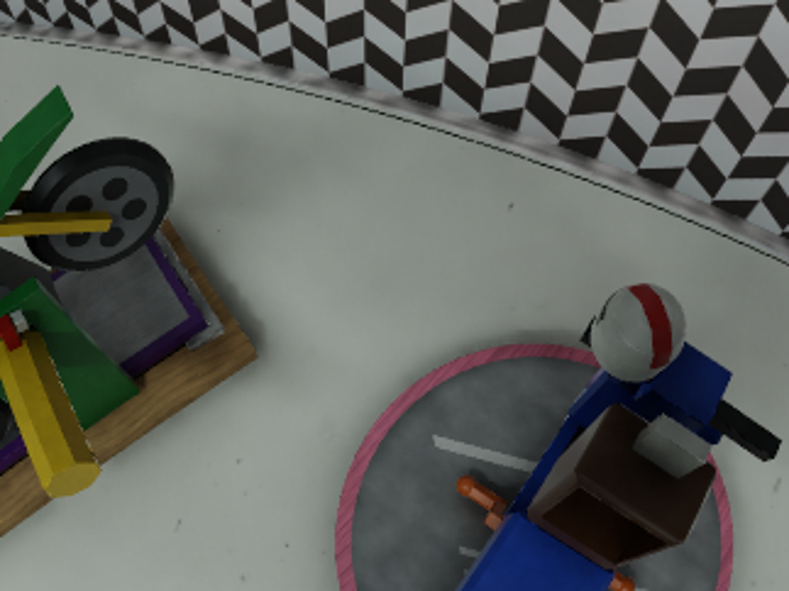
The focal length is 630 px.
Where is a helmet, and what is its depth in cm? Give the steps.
Pixel: (619, 343)
Endpoints: (607, 300), (670, 363)
Apparent span = √((670 − 607)² + (363 − 300)²) = 89 px
True span ≈ 2.0 cm
Distance = focal length × true span ÷ apparent span = 630 × 2.0 ÷ 89 = 14.2 cm
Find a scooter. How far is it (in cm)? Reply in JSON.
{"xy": [538, 575], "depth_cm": 17.7}
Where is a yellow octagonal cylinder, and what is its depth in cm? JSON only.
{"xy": [45, 389], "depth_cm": 16.7}
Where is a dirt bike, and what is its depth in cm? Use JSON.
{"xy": [103, 194], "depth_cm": 17.6}
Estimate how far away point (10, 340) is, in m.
0.168
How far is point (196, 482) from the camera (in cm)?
25.5
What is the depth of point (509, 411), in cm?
24.6
